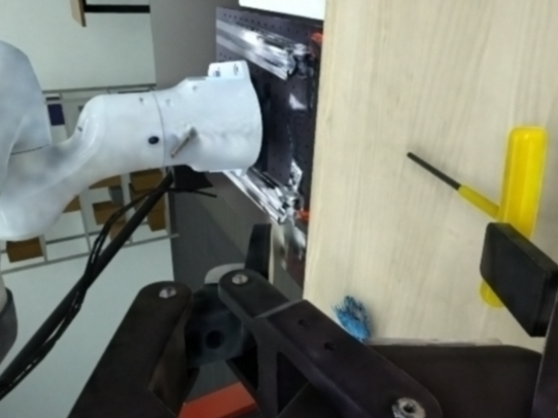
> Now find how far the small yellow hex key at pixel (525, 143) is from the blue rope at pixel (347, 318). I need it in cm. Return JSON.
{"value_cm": 22.7}
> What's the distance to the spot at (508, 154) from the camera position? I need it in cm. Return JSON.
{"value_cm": 17.0}
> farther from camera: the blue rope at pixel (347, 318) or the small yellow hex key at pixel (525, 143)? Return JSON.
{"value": "blue rope"}
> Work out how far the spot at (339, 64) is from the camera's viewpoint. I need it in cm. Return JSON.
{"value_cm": 33.1}
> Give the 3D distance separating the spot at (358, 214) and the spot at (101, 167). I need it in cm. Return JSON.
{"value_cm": 36.9}
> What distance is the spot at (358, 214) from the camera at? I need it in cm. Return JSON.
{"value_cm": 34.6}
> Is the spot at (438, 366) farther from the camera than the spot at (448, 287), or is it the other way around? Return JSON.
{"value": "spot at (448, 287)"}
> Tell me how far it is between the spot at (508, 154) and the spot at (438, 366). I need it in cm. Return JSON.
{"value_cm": 11.3}
